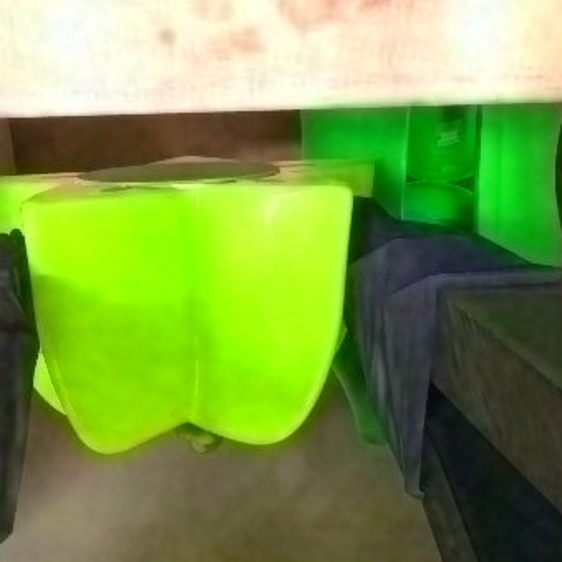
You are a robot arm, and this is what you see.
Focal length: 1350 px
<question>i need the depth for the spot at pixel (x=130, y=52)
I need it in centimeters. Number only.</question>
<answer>9.7</answer>
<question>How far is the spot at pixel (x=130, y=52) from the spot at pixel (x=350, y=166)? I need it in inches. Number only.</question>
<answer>2.4</answer>
